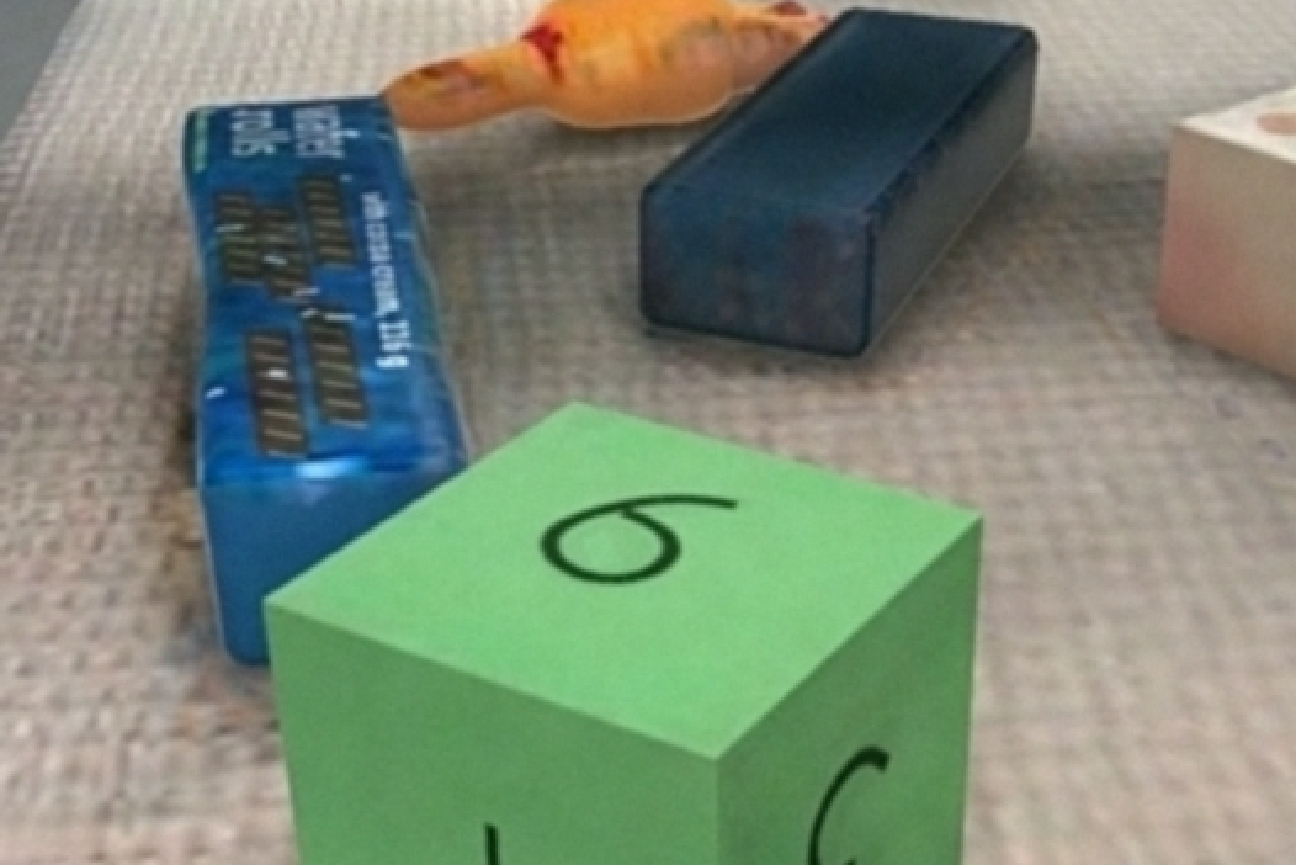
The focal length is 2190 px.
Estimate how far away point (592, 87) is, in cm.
61.2
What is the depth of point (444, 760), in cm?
27.5
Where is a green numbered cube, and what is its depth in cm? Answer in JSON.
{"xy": [705, 829], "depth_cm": 25.6}
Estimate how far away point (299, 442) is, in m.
0.38
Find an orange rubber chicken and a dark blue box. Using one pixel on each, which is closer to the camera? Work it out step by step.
Orange rubber chicken: pixel (595, 40), depth ≈ 61.0 cm
Dark blue box: pixel (834, 161), depth ≈ 51.5 cm
Compare the depths: 51.5 < 61.0
Closer to the camera: dark blue box
